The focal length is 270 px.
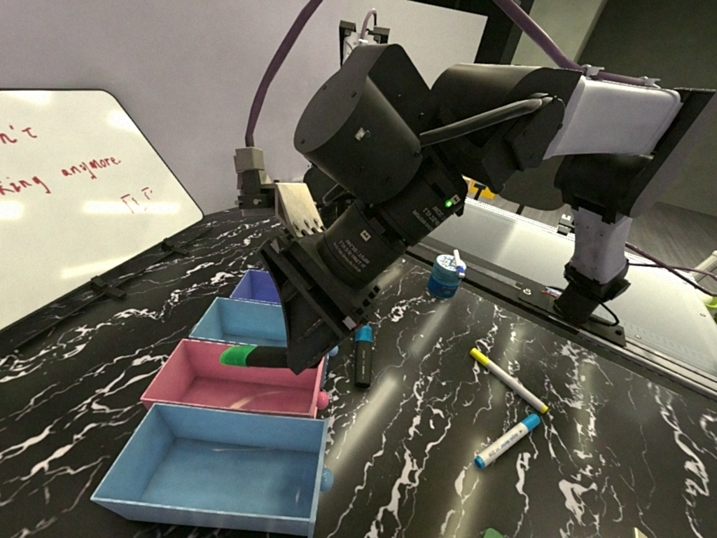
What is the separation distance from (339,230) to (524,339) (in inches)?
18.58

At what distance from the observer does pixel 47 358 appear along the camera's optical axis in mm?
353

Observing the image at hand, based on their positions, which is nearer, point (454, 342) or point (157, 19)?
point (454, 342)

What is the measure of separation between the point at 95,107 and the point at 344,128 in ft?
2.213

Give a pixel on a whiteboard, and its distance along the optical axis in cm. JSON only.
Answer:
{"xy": [109, 191], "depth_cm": 49.9}

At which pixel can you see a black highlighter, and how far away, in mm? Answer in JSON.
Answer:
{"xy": [365, 366], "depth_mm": 394}

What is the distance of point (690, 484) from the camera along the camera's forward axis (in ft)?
1.112

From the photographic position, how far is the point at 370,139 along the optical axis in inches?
5.35

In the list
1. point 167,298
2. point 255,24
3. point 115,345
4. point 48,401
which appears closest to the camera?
point 48,401

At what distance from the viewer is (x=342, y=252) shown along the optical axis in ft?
0.669

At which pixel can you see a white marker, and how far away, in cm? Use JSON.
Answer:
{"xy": [516, 388], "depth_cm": 40.7}

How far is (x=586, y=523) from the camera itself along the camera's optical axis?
291 millimetres

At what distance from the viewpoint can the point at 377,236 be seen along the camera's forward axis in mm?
195

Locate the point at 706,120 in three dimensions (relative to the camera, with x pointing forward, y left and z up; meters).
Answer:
(0.253, -0.326, 0.139)

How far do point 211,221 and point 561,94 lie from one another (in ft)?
2.397

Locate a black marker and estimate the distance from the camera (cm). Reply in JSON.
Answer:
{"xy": [279, 359], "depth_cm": 26.2}

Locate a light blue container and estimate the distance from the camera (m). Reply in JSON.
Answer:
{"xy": [154, 479], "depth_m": 0.269}

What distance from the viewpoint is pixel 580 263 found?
469mm

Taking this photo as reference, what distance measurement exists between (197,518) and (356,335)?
0.275m

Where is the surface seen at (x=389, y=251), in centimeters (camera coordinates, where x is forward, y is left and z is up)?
(20.2, -2.3, 1.3)

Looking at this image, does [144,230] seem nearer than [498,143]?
No

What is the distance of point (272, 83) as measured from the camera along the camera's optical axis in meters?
0.792

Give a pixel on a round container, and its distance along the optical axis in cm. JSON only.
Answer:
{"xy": [451, 286], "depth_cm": 55.2}
